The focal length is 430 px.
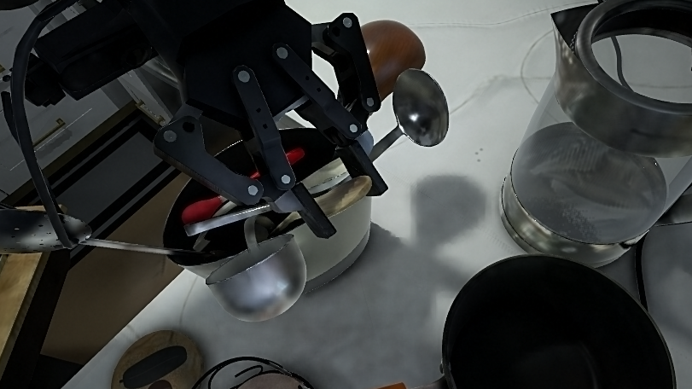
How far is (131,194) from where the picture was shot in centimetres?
177.4

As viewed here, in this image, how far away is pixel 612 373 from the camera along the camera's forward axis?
1.272 ft

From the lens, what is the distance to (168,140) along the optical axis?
0.700 feet

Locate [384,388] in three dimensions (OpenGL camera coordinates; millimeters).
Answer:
(29, -146, -318)

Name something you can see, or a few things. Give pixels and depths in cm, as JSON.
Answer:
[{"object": "metal ladle", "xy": [270, 286], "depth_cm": 26.9}, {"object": "pot", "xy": [554, 374], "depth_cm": 41.6}, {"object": "steel skimmer", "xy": [8, 221], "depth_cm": 26.6}, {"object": "metal spoon", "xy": [430, 104], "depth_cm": 35.0}, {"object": "wooden spoon", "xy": [333, 206], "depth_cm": 25.4}]

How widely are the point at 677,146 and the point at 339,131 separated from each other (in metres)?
0.24

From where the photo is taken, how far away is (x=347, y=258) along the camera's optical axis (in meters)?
0.48

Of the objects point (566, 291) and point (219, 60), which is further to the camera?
point (566, 291)

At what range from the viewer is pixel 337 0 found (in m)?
0.77

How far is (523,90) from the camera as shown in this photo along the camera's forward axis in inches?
23.90

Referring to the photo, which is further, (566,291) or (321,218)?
(566,291)

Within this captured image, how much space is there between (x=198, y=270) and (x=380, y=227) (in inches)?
8.93

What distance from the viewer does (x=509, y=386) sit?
16.40 inches

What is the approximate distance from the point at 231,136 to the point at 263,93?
901 millimetres

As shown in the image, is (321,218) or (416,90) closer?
(321,218)

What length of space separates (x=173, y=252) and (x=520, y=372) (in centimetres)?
35.6

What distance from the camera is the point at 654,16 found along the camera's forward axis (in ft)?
1.13

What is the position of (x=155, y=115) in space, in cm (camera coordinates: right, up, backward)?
(-73.2, 30.2, -169.9)
